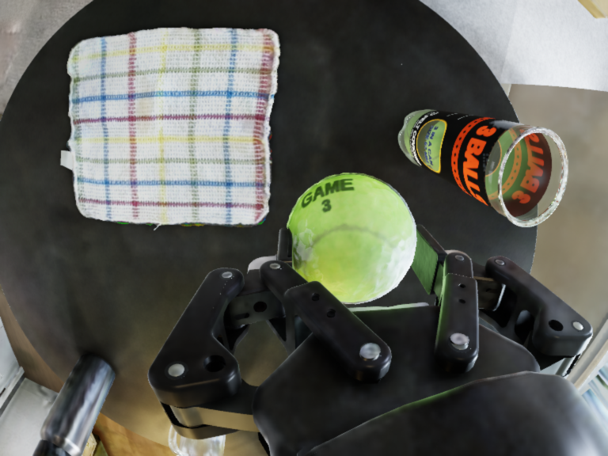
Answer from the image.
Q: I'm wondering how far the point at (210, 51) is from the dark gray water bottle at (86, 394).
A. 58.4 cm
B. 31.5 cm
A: A. 58.4 cm
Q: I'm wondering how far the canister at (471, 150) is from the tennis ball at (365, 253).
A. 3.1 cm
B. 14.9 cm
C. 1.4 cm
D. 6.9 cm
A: B. 14.9 cm
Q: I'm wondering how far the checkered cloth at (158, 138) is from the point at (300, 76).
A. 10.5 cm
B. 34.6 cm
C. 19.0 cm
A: C. 19.0 cm
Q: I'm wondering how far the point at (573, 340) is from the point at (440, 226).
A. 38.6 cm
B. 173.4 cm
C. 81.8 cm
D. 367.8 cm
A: A. 38.6 cm
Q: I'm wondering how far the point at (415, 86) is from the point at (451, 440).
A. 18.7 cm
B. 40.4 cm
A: B. 40.4 cm
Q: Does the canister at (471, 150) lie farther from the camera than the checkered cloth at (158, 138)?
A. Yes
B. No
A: B. No
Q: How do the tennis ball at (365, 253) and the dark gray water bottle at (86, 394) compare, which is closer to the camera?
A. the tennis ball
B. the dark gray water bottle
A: A. the tennis ball
